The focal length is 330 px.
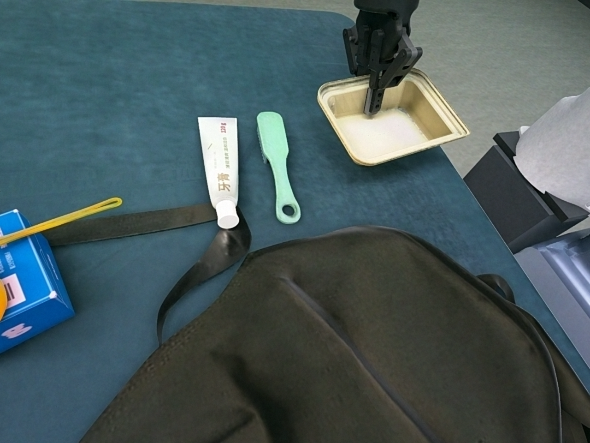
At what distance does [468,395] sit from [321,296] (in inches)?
5.89

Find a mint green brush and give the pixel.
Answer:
(269,143)

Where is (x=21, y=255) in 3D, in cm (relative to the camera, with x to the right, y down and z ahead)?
(-21.7, 2.7, 26.2)

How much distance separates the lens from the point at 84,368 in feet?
0.89

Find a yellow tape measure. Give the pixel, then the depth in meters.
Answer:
(51, 224), 0.279 meters

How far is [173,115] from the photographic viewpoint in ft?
1.47

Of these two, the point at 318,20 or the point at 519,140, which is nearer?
the point at 519,140

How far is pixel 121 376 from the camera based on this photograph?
0.898ft

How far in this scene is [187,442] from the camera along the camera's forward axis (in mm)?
226

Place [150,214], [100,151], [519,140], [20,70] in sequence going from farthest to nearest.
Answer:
1. [519,140]
2. [20,70]
3. [100,151]
4. [150,214]

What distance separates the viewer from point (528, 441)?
0.863ft

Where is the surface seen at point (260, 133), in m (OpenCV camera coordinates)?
(-0.045, -0.115, 0.429)

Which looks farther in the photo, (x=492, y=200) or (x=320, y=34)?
(x=320, y=34)

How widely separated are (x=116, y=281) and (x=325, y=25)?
0.61 meters

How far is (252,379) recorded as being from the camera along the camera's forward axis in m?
0.26

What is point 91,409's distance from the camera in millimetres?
258

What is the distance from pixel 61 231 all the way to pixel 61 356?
0.404 ft

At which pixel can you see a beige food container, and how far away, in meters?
[426, 109], 0.469 meters

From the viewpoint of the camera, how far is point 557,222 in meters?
0.52

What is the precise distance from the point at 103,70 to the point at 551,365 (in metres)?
0.63

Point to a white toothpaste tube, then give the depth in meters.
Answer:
[214, 136], 0.426 meters
